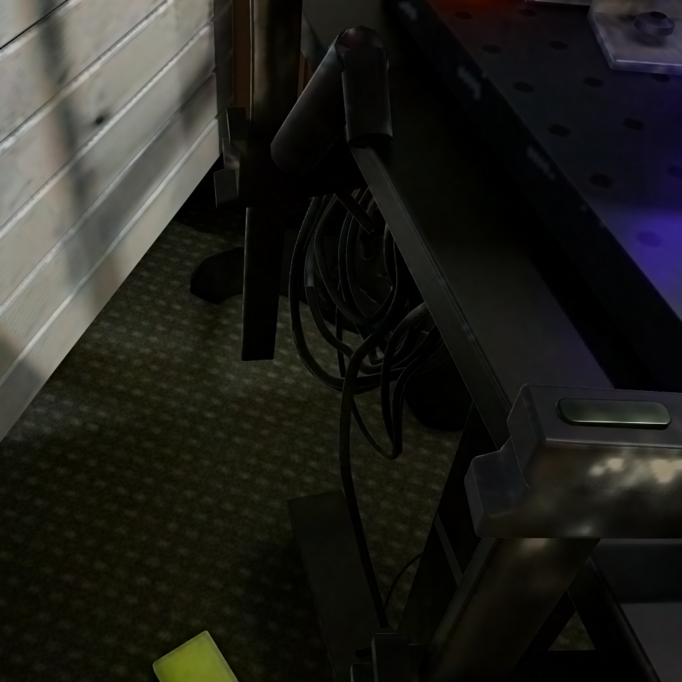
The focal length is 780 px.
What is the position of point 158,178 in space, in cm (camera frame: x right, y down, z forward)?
(-24.3, -21.6, 104.0)

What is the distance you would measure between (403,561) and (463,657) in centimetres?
82.6

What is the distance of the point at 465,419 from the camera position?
1.110 meters

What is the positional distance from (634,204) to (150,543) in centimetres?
85.7

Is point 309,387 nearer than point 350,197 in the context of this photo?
No

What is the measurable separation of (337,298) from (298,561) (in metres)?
0.651

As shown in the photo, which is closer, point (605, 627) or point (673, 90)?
point (605, 627)

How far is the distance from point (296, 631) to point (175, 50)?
72.2cm

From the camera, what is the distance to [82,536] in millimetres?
954

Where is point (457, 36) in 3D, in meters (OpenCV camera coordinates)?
(0.040, -0.105, 0.269)

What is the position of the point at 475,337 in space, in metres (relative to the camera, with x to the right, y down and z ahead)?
(0.034, -0.001, 0.196)

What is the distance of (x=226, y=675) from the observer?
834mm

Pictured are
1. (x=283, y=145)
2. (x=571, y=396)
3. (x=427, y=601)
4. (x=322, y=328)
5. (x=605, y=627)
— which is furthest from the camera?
(x=427, y=601)

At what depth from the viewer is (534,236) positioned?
0.226 metres

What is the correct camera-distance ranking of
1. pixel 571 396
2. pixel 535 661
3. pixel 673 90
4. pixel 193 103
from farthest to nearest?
pixel 193 103
pixel 673 90
pixel 535 661
pixel 571 396

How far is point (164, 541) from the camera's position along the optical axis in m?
0.959

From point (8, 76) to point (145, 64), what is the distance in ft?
0.849

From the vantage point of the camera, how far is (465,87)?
0.268m

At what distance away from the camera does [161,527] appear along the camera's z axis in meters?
0.972

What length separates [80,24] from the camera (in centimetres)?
77.1

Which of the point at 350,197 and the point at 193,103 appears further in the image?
the point at 193,103

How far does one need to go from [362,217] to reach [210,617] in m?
0.663

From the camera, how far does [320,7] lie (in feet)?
1.039
